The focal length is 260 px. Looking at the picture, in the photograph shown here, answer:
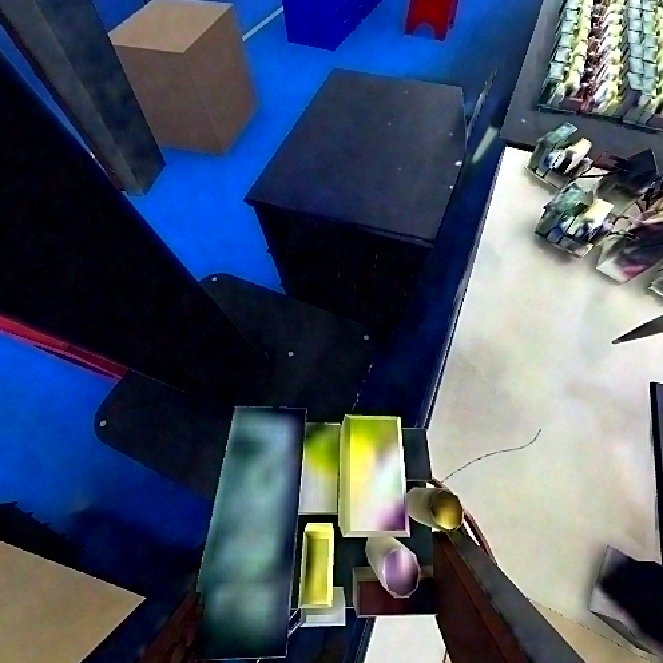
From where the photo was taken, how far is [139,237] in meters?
0.275

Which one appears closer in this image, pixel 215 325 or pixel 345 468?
pixel 345 468

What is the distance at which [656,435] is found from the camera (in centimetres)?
16.9

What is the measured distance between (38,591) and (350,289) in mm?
833

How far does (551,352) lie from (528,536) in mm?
147

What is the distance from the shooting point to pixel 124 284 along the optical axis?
264 millimetres

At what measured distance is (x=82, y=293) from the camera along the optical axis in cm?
24.1

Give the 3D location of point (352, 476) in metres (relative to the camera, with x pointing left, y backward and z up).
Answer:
(-0.006, -0.056, -0.035)

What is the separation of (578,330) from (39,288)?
45.3cm

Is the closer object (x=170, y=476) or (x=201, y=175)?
(x=170, y=476)

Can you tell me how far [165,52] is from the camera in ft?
4.329

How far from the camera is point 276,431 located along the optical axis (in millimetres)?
58

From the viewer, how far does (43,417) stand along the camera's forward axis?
98.6cm

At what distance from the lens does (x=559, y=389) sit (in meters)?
0.194

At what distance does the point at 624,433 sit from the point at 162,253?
463mm

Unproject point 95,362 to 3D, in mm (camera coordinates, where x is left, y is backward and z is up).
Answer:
(557, -653, -89)

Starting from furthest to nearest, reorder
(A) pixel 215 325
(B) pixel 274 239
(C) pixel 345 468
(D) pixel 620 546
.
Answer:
(B) pixel 274 239
(A) pixel 215 325
(D) pixel 620 546
(C) pixel 345 468
